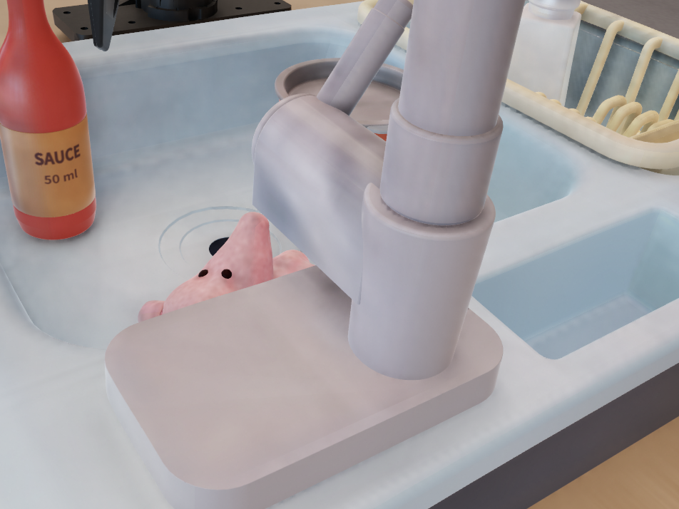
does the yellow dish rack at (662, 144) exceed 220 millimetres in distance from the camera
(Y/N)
Y
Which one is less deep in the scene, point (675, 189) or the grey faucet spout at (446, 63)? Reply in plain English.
The grey faucet spout at (446, 63) is the nearer one.
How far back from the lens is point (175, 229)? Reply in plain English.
It's 328 millimetres away.
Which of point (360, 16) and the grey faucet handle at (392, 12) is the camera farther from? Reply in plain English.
Point (360, 16) is farther.
